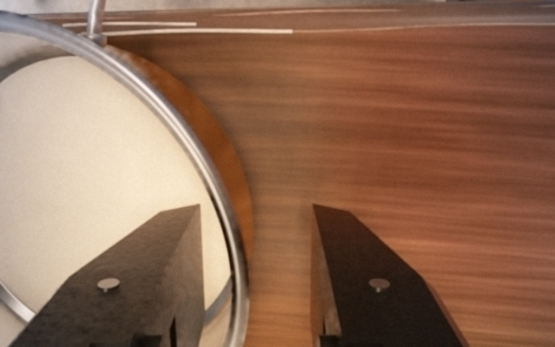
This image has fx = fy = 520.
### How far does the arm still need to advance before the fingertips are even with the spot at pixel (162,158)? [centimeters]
2.6 centimeters

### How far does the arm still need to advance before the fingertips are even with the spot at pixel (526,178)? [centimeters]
1.3 centimeters

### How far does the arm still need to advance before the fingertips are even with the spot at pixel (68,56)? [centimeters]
3.0 centimeters

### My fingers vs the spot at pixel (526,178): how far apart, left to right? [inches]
2.3 inches right

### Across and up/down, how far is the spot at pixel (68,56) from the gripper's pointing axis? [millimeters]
46 millimeters left / 39 millimeters up

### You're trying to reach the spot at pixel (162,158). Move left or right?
left

